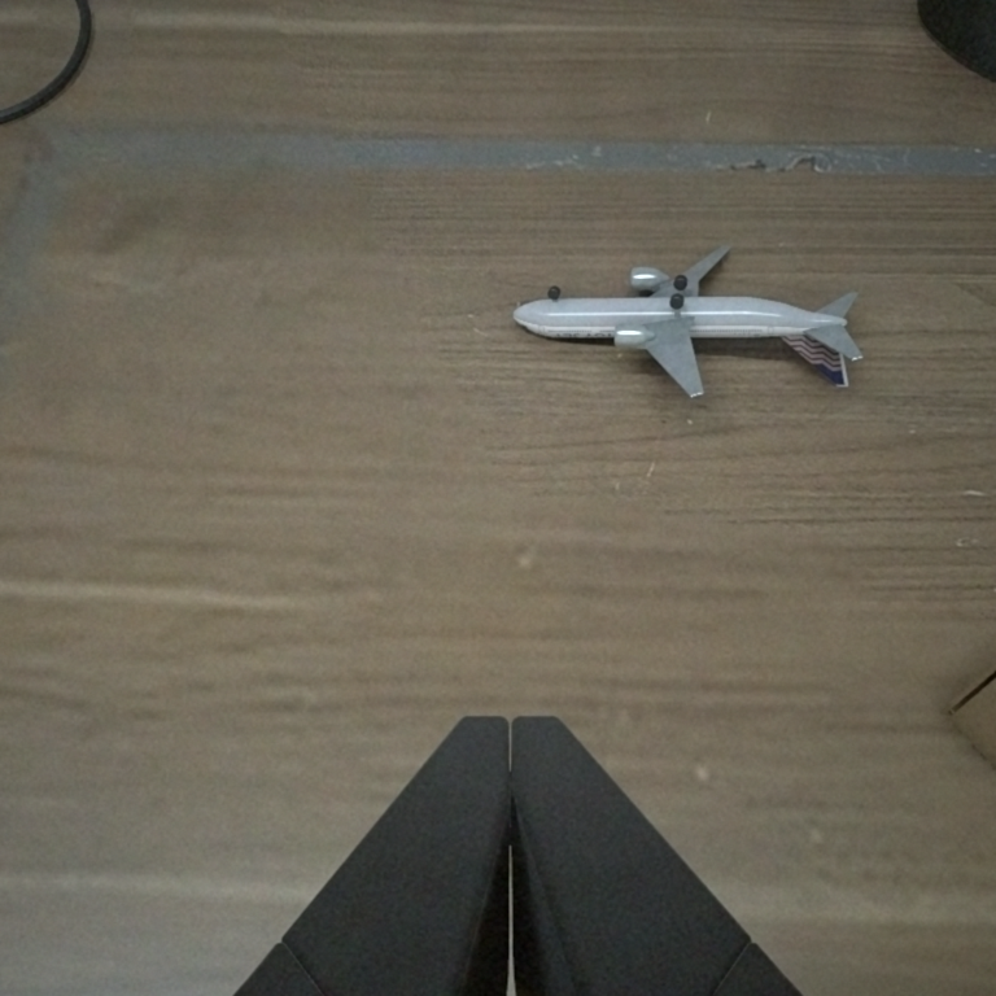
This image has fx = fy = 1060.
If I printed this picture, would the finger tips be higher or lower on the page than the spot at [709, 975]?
higher
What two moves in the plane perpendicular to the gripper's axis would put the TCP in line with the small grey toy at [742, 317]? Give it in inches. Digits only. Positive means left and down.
(-3.9, +1.4)
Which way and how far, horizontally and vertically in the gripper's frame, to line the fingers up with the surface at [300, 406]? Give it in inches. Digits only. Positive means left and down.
(+3.4, +2.9)
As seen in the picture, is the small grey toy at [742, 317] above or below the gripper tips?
above
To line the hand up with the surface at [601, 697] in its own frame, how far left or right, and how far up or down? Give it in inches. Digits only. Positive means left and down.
(-1.5, +6.1)
